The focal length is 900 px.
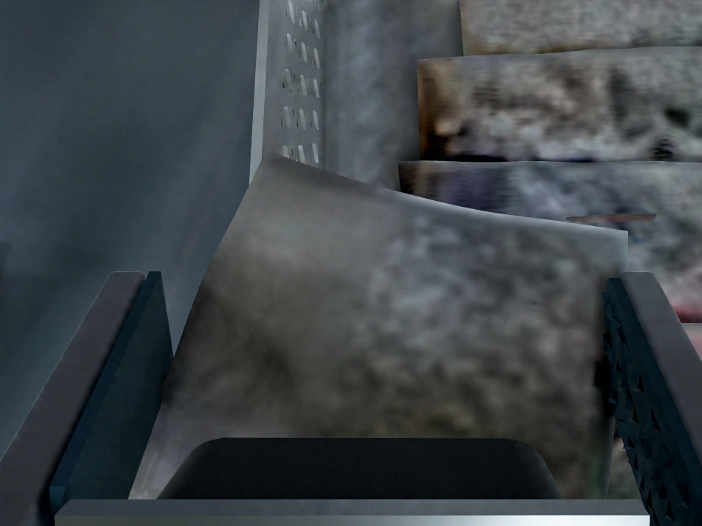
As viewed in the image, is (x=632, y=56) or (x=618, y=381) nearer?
(x=618, y=381)

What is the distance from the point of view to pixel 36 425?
0.122m

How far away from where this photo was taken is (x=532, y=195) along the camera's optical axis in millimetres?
272

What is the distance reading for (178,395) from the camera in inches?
6.21

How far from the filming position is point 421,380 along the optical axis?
0.497 ft

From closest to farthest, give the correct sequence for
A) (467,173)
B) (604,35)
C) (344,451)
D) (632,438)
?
(344,451), (632,438), (467,173), (604,35)

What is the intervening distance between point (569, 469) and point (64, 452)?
77 millimetres

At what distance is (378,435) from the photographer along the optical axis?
5.89 inches

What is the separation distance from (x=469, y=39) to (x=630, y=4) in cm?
5.8

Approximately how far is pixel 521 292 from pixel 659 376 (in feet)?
0.109

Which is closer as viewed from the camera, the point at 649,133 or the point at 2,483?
the point at 2,483

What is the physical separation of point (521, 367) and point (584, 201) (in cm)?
13.4

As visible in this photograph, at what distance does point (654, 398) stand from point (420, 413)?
4.0cm

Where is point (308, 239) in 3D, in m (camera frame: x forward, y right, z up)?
(0.168, -0.008, 0.004)

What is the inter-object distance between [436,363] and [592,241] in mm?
37

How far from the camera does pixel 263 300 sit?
164mm

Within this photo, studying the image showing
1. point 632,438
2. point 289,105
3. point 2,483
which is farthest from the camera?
point 289,105

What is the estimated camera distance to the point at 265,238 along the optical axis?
0.550ft

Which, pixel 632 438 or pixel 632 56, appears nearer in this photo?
pixel 632 438

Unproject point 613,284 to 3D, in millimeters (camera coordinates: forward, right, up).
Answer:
(151, 44, -4)

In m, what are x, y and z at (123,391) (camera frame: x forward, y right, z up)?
(0.135, -0.034, -0.019)

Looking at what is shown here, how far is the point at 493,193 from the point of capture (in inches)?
10.76

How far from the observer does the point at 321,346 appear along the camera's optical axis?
15.9 centimetres
